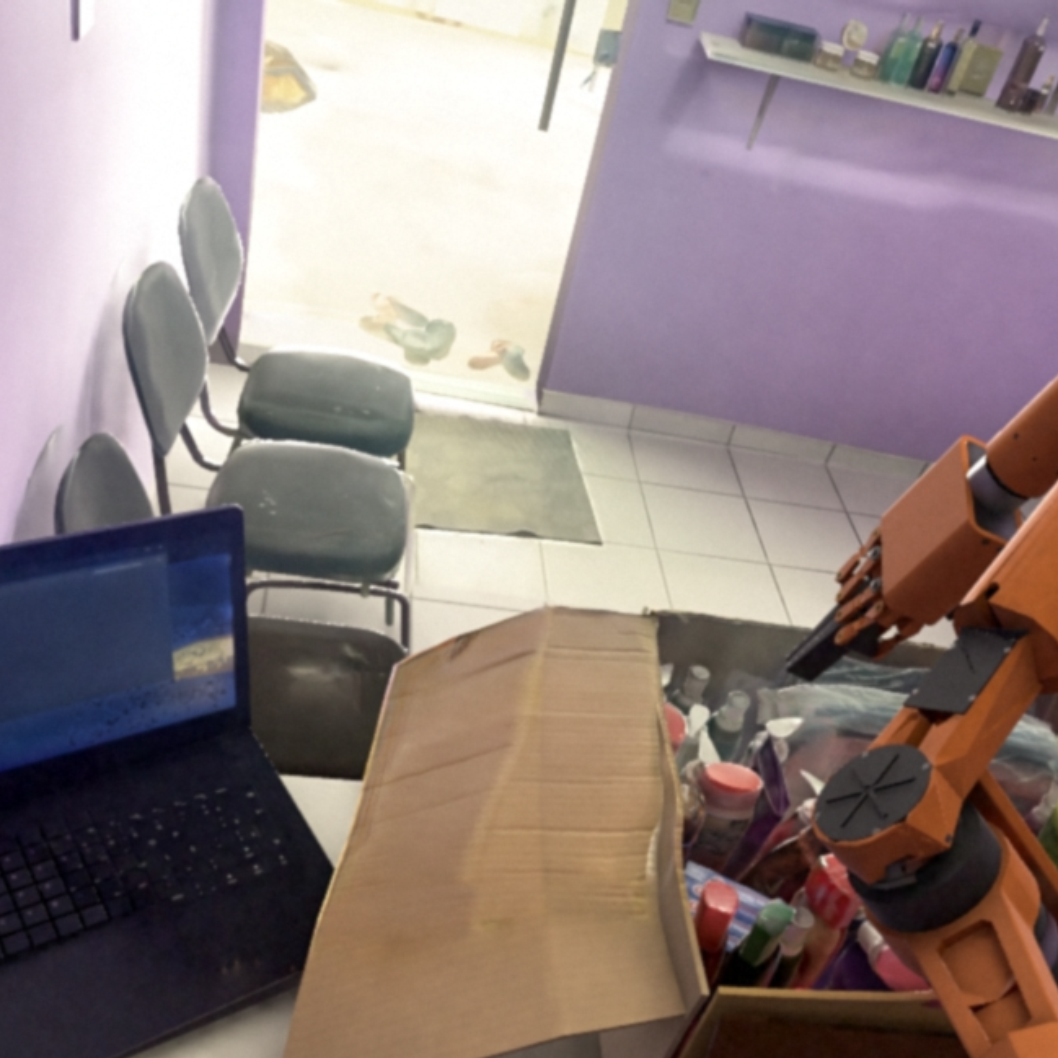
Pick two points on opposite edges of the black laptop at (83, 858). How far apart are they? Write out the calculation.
Actual size ≈ 38.4 cm
Edge pixels: (2, 544), (134, 1056)
Size in pixels = √((134 − 2)² + (1056 − 544)²) = 529 px
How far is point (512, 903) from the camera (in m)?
0.865
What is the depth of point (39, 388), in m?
1.655
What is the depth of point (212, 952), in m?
0.930
